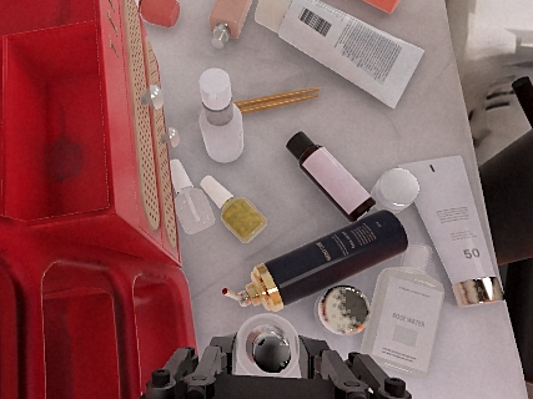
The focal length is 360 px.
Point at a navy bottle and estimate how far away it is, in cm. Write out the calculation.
Location: (352, 238)
Edges: (276, 284), (403, 226)
Size in the image = sqrt((403 - 276)**2 + (284 - 226)**2) = 140 px
Real size ~ 11.6 cm
Distance = focal length * real size / size in the image = 360 * 11.6 / 140 = 29.8 cm
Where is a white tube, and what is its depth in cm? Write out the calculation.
Location: (454, 197)
Edges: (429, 159), (463, 281)
Size in the image = sqrt((463 - 429)**2 + (281 - 159)**2) = 127 px
Real size ~ 12.2 cm
Distance = focal length * real size / size in the image = 360 * 12.2 / 127 = 34.6 cm
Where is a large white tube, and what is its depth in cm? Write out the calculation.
Location: (317, 20)
Edges: (284, 17), (409, 79)
Size in the image = sqrt((409 - 284)**2 + (79 - 17)**2) = 140 px
Real size ~ 14.3 cm
Distance = focal length * real size / size in the image = 360 * 14.3 / 140 = 36.8 cm
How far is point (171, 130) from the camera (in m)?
0.30
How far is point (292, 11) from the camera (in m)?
0.36
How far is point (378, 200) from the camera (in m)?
0.33
